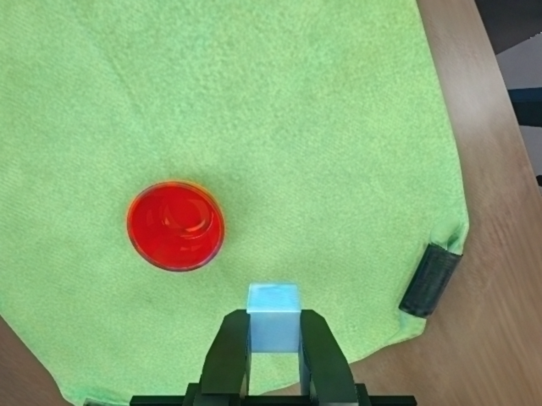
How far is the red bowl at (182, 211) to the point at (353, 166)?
Roughly 3.9 inches
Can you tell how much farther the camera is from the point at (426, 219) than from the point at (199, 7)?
Roughly 1.3 inches
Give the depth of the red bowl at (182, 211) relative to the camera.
Roughly 7.0 inches
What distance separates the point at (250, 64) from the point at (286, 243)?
Roughly 3.9 inches
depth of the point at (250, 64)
Roughly 6.3 inches
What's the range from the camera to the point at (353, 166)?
Roughly 6.9 inches
